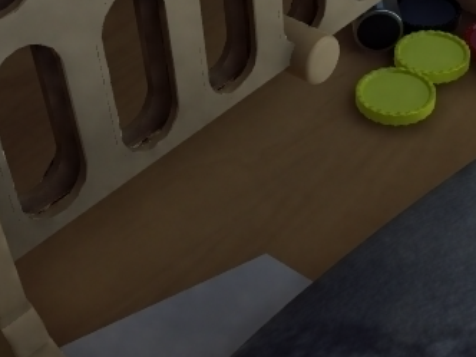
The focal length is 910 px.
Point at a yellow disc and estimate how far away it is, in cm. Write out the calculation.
Position in the image: (442, 46)
Edge pixels: (399, 40), (467, 68)
Apparent size = √((467 − 399)² + (68 − 40)²) = 74 px
Actual size ≈ 3.3 cm
Distance = focal length × actual size / apparent size = 910 × 3.3 / 74 = 40.6 cm
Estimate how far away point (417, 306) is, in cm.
19.0
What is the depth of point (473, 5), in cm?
41.3
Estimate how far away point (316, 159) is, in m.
0.34
